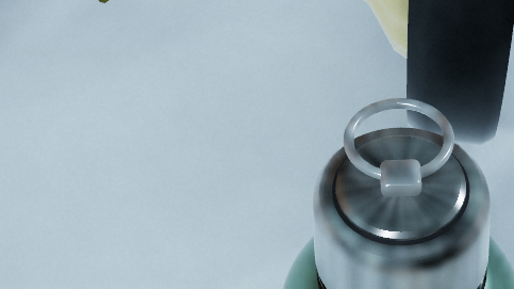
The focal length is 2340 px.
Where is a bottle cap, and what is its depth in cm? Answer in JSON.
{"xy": [382, 234], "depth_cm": 56.6}
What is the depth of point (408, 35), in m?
0.68
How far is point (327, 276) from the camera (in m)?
0.59
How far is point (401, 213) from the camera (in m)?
0.57
